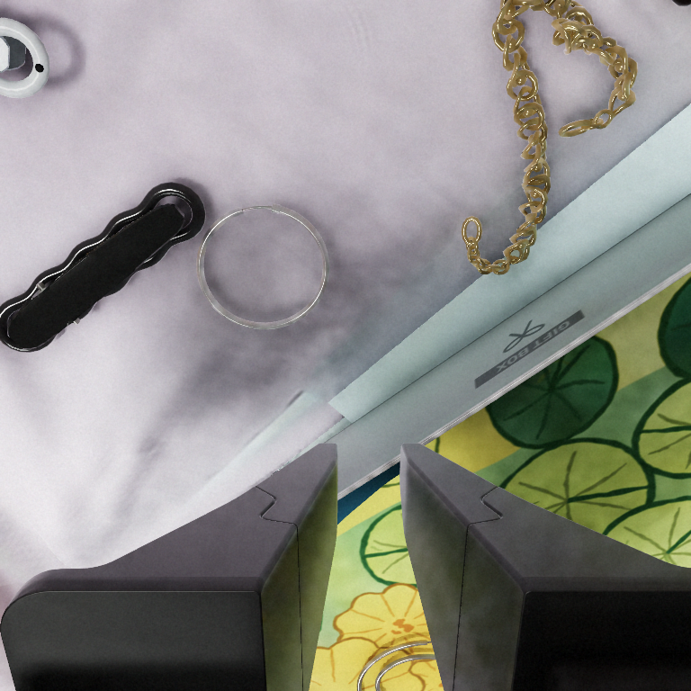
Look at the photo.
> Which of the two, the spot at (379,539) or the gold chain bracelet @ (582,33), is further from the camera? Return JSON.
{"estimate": "spot at (379,539)"}
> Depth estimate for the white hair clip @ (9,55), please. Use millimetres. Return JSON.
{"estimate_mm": 142}
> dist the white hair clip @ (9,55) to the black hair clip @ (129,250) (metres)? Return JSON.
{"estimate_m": 0.047}
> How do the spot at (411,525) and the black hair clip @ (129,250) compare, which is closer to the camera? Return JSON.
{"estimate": "spot at (411,525)"}
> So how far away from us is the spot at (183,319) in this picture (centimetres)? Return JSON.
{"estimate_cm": 18.4}
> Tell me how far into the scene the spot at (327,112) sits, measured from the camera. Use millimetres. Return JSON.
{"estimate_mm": 163}
